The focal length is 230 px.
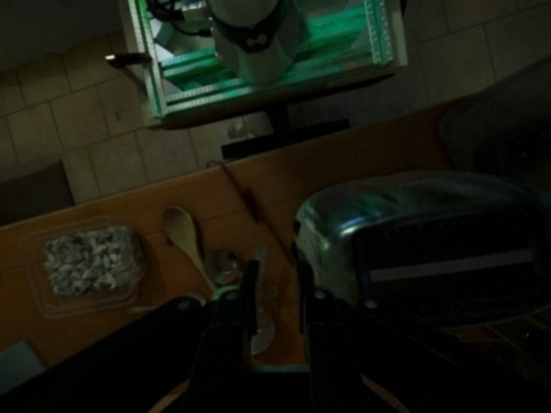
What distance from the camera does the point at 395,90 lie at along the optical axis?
117.4 centimetres

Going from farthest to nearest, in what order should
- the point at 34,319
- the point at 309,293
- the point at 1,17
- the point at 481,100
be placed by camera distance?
the point at 1,17 → the point at 34,319 → the point at 481,100 → the point at 309,293

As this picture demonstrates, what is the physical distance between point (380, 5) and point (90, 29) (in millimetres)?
1555

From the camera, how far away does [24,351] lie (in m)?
0.455

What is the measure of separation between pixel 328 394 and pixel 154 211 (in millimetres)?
435

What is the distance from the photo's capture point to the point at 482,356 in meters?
0.063

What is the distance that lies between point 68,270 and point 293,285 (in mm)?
382

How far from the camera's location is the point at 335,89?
55.1 cm

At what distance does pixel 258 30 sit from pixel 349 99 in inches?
39.29

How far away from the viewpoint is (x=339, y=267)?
8.21 inches

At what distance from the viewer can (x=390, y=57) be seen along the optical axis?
444mm

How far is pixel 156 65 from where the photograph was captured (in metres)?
0.495

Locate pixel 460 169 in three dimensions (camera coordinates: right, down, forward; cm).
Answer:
(28.2, -5.7, 35.6)

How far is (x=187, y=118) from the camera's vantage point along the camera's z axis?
535mm

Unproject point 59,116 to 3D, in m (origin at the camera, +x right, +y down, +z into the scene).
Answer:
(-1.267, -0.527, 1.366)

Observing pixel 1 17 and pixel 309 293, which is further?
pixel 1 17

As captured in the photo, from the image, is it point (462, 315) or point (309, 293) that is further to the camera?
point (462, 315)
